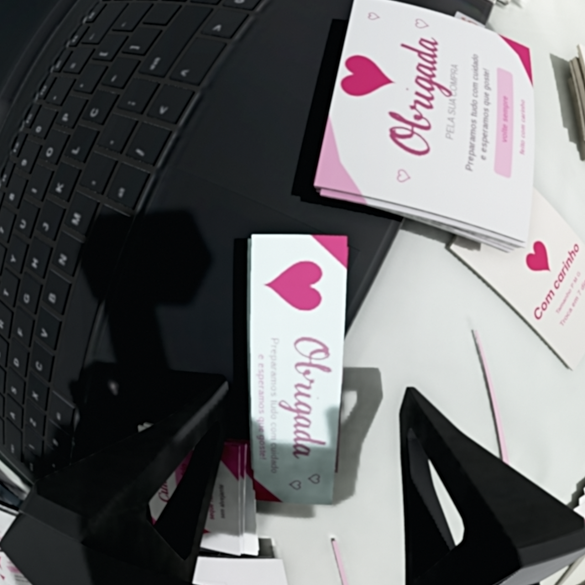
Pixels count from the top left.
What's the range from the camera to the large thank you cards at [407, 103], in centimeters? 8.8 cm
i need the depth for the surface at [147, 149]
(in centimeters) 11.4 cm
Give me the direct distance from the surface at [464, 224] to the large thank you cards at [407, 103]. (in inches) 1.7 in
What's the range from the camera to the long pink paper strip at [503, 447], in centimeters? 11.7 cm
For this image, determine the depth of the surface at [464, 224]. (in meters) 0.091 m
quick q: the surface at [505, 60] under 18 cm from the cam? yes
